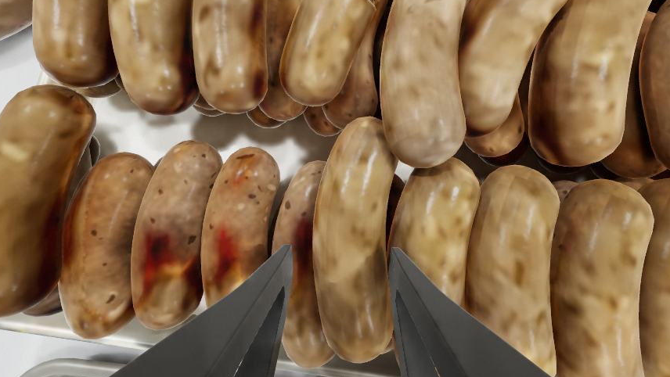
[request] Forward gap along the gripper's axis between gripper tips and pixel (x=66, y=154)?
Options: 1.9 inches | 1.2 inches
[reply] 1.2 inches
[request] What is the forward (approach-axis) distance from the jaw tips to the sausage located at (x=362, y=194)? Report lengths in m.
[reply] 0.012 meters
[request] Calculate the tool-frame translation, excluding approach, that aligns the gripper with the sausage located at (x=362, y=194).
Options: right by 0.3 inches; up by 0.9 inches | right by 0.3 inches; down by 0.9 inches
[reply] right by 0.3 inches; up by 0.9 inches
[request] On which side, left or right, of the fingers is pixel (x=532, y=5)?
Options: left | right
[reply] right
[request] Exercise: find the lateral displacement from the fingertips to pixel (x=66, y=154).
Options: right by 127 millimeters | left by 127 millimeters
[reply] left by 127 millimeters
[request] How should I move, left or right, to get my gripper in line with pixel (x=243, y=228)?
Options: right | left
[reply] left
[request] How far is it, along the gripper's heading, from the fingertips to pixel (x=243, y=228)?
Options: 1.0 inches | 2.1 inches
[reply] 1.0 inches
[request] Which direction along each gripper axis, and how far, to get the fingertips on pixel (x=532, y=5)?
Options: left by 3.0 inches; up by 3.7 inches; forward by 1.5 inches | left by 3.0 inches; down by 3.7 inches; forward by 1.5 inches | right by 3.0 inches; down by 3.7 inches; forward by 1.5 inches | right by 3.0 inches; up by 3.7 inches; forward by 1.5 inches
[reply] right by 3.0 inches; up by 3.7 inches; forward by 1.5 inches
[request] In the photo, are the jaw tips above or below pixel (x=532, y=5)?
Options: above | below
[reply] below
